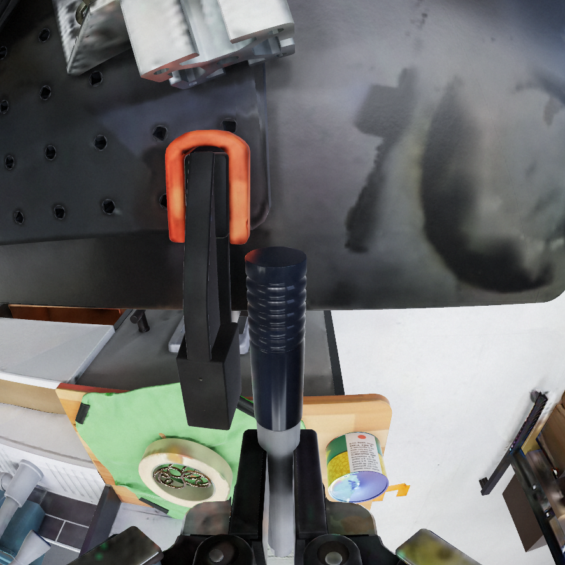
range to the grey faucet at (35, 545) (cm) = 31.9
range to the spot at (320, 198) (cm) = 13.6
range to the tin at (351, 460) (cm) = 33.2
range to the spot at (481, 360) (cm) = 102.1
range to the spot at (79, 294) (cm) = 15.9
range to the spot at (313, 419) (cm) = 36.1
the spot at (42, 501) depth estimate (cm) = 46.7
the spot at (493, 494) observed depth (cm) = 138.4
